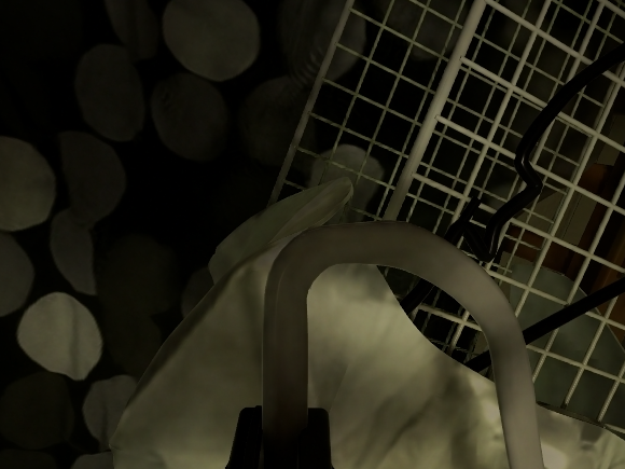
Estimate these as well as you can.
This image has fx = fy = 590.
1. If I'm looking through this camera, how far away is the black clothes hanger at (526, 169)? Answer in a sentence.
The black clothes hanger at (526, 169) lies at roughly 271mm from the camera.
2. What's the camera's distance to the spot at (91, 466)? Answer in a sentence.
The picture puts the spot at (91, 466) at a depth of 595mm.
3. I want to know how far the spot at (27, 205) is from the camera. Answer in a sentence.
Looking through the camera, the spot at (27, 205) is about 517mm away.
4. Is the spot at (445, 114) less than 300mm away from where the picture was taken? (Y/N)
N
